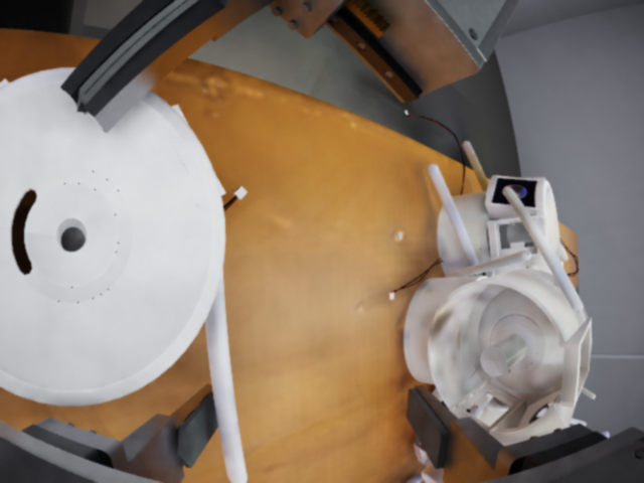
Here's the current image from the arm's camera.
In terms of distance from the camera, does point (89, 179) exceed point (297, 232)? No
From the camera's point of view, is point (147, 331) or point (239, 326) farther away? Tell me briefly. Point (239, 326).
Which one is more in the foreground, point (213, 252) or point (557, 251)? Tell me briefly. Point (213, 252) is in front.
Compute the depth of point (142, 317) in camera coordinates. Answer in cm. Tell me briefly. Its depth is about 8.6 centimeters.
